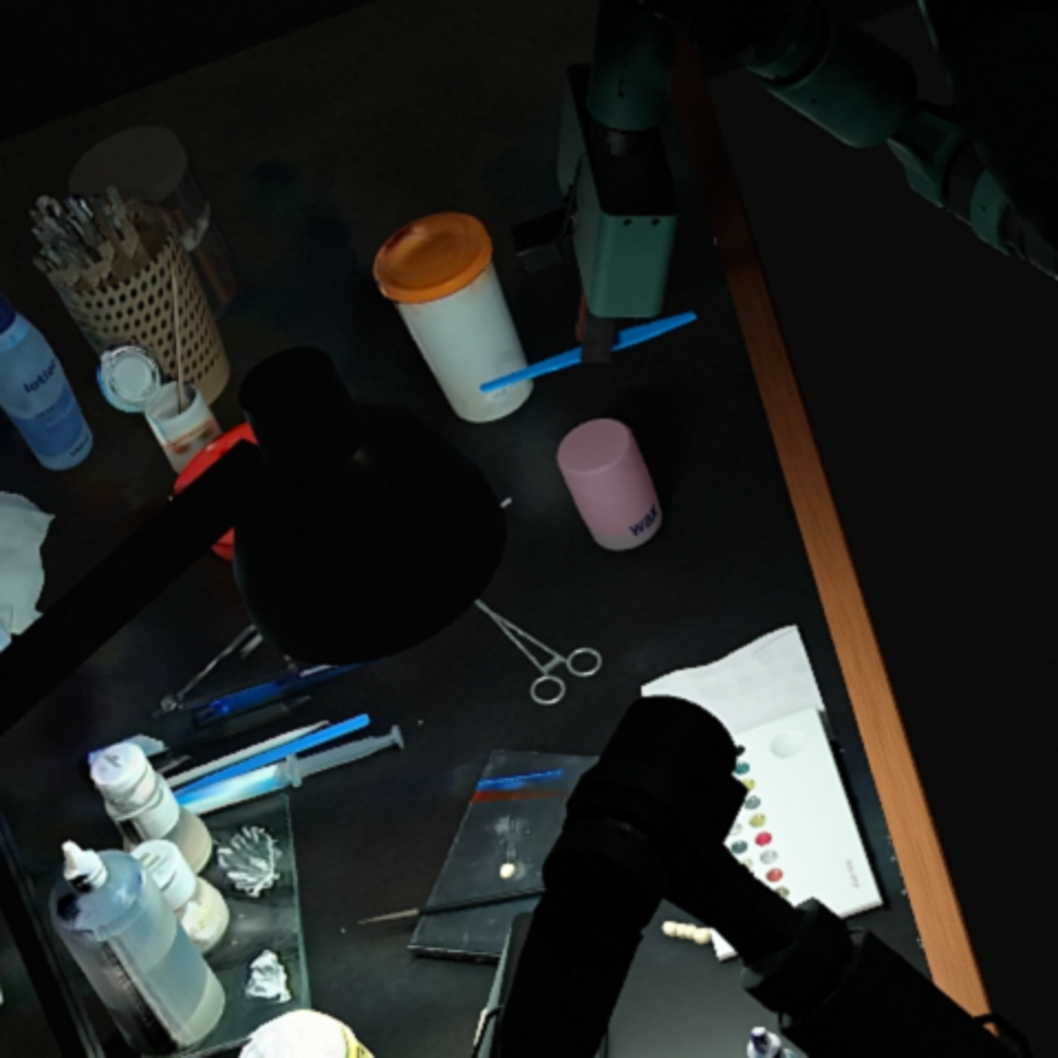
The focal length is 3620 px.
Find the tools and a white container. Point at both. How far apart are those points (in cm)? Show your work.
Tools: pixel (89, 254), depth ~ 235.8 cm
White container: pixel (452, 307), depth ~ 225.8 cm
Difference in the image plane ~ 23.8 cm
Depth difference = 235.8 - 225.8 = 10.0 cm
Total distance = sqrt(difference in the image plane**2 + depth difference**2) = sqrt(23.8**2 + 10.0**2) = 25.8 cm
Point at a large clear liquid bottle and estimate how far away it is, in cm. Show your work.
Location: (162, 964)
Edges: (90, 983), (182, 925)
Size in pixels = sqrt((182 - 90)**2 + (983 - 925)**2) = 109 px
Physical size ~ 6.0 cm
Depth = focal length * physical size / size in pixels = 3620 * 6.0 / 109 = 199.3 cm
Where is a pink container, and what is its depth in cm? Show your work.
Location: (618, 492)
Edges: (584, 423), (635, 546)
Size in pixels = sqrt((635 - 584)**2 + (546 - 423)**2) = 133 px
Physical size ~ 8.2 cm
Depth = focal length * physical size / size in pixels = 3620 * 8.2 / 133 = 223.2 cm
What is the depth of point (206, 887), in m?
2.08
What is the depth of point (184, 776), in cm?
219.5
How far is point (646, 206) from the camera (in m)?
2.04
